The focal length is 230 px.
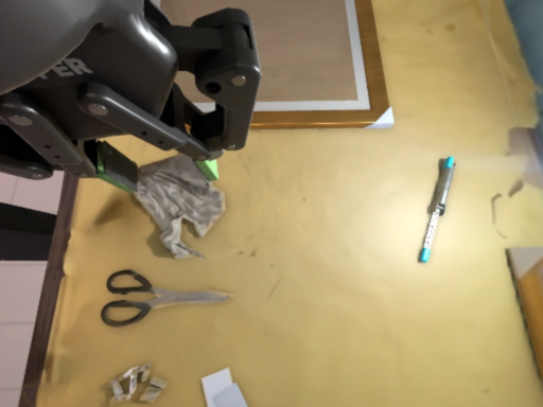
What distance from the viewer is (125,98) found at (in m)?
0.084

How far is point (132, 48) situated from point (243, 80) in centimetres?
3.4

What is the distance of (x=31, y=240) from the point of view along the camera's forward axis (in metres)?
0.713

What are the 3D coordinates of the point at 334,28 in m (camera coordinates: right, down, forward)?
(0.123, -0.341, 0.450)

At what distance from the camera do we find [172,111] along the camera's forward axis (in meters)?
0.109

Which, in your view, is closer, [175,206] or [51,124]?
[51,124]

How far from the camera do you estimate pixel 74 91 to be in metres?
0.078

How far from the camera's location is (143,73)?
76 mm

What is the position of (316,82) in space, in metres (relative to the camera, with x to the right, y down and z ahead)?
(0.081, -0.219, 0.419)

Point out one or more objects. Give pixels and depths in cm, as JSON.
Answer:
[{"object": "grey cloth rag", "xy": [178, 190], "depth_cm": 36.5}, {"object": "scissors", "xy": [221, 297], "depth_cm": 32.8}]

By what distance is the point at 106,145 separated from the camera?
14.4cm

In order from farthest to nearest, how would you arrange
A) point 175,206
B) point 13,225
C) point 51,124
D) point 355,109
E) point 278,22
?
point 13,225 → point 278,22 → point 355,109 → point 175,206 → point 51,124

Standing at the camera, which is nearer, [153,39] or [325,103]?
[153,39]

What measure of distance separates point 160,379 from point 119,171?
0.300 m

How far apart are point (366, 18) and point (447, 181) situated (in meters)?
0.347

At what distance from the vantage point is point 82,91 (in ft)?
0.243

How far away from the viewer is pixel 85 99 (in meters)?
0.075

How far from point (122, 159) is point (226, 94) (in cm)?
11.1
